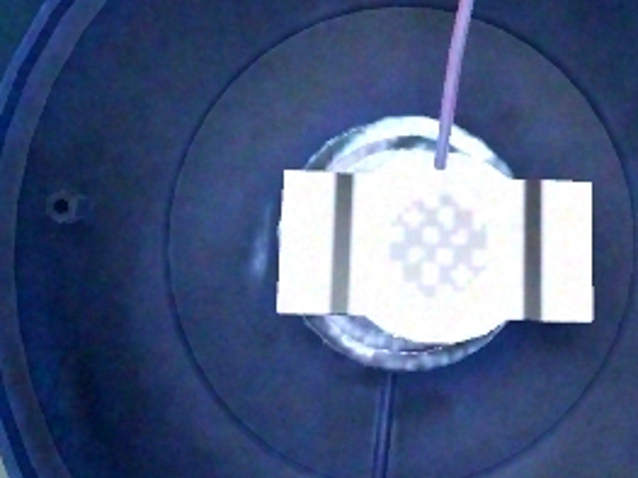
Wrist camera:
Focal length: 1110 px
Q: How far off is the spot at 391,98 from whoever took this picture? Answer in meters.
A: 0.152 meters
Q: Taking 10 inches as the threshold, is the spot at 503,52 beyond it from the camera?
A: no
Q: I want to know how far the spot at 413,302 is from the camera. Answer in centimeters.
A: 14.0 centimeters
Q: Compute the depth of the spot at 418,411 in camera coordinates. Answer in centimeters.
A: 15.3 centimeters
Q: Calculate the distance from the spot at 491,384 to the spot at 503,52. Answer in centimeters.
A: 4.6 centimeters
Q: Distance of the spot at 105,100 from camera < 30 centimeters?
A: yes
